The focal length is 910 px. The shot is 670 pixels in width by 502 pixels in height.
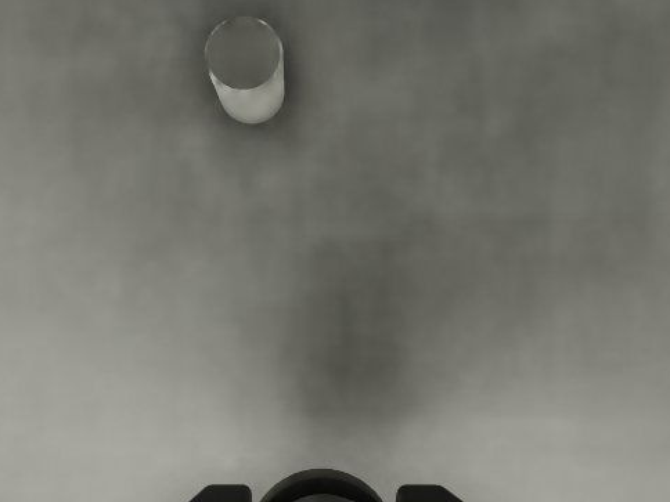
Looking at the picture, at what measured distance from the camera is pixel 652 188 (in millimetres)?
106

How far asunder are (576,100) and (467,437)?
0.134 ft

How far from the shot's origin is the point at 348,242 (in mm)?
105

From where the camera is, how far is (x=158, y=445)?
10.3cm

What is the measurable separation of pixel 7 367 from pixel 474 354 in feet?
0.175

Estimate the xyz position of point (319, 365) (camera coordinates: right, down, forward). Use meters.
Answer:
(-0.002, 0.013, 0.104)

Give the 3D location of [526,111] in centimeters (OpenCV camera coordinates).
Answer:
(2.2, -1.6, 10.6)

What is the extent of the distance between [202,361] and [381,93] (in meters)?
0.037

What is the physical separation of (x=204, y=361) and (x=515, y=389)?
3.6cm

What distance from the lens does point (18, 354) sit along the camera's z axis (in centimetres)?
10.3

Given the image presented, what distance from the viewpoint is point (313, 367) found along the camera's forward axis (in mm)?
104

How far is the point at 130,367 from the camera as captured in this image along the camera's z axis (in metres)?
0.103

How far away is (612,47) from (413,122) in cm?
2.5

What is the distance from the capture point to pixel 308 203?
0.104 meters

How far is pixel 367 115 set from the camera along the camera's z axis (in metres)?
0.105

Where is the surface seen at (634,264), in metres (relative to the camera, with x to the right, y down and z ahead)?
(0.034, 0.002, 0.106)

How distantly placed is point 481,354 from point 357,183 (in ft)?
0.079

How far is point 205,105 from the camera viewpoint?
0.104 meters
